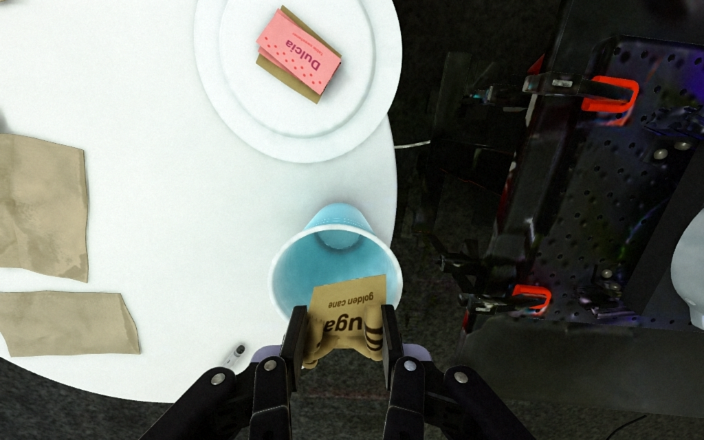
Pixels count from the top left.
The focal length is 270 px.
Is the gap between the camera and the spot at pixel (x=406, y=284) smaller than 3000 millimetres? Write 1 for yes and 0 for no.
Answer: 1
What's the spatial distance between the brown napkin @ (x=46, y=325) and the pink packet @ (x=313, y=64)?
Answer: ~453 millimetres
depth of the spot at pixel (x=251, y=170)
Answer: I'd say 279 millimetres.
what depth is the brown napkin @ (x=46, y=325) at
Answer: Looks like 333 millimetres.
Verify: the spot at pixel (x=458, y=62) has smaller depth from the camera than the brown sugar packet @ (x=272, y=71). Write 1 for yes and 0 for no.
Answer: 0
